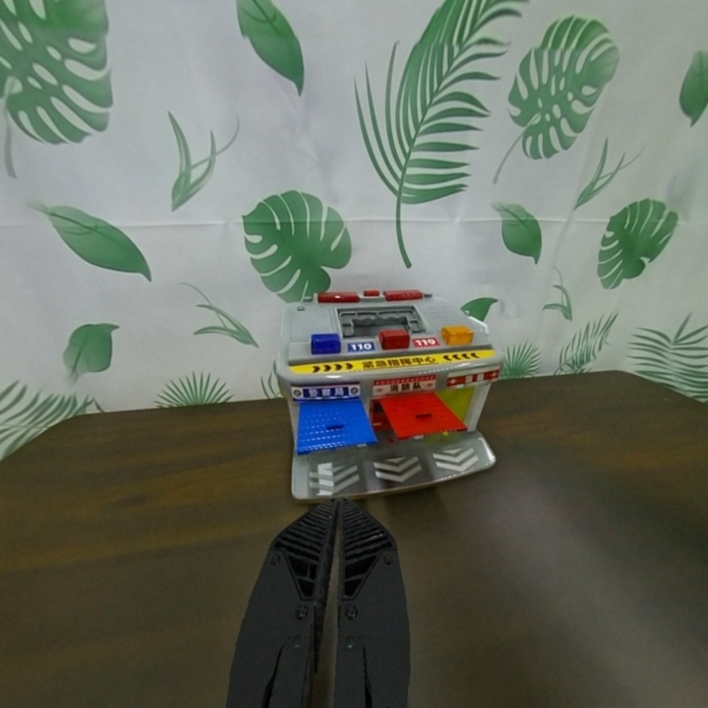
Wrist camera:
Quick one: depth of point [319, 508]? 131mm
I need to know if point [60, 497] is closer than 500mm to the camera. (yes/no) Yes
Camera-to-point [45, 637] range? 146mm
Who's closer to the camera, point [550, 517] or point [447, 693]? Point [447, 693]
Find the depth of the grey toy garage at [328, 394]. 193mm
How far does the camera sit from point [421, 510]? 217mm
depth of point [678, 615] 157mm
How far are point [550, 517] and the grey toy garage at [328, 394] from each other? 243mm
